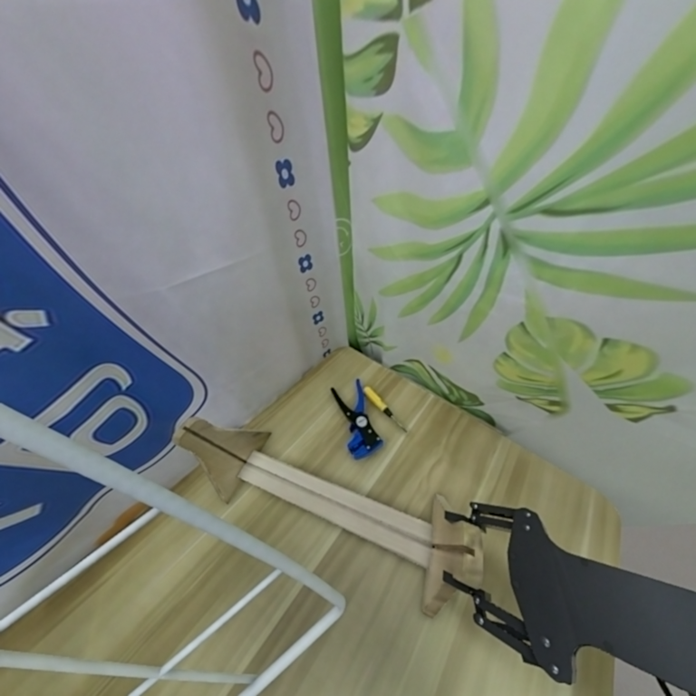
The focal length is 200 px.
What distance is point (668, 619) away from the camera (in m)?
0.116

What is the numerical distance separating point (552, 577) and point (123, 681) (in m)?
0.507

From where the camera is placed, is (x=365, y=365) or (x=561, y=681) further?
(x=365, y=365)

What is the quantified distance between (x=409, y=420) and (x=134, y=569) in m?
0.525

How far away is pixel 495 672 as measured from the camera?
0.227 metres

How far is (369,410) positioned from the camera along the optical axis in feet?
1.512

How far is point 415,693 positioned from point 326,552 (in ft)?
0.508

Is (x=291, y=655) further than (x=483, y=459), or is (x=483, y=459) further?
(x=483, y=459)

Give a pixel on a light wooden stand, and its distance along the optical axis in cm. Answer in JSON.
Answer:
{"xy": [226, 453], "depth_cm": 34.2}

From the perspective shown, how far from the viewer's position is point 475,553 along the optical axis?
6.48 inches

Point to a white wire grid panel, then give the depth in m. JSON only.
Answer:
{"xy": [38, 433], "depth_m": 0.038}

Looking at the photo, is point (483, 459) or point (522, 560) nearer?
point (522, 560)

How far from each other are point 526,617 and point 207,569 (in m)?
0.411

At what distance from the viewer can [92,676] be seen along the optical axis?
25.7cm

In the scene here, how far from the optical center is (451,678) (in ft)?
0.749

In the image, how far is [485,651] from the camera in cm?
23.7

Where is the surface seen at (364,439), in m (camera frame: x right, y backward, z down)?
(0.033, -0.399, 0.180)

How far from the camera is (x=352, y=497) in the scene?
334mm

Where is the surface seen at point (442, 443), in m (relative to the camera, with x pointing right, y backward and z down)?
(0.186, -0.396, 0.188)
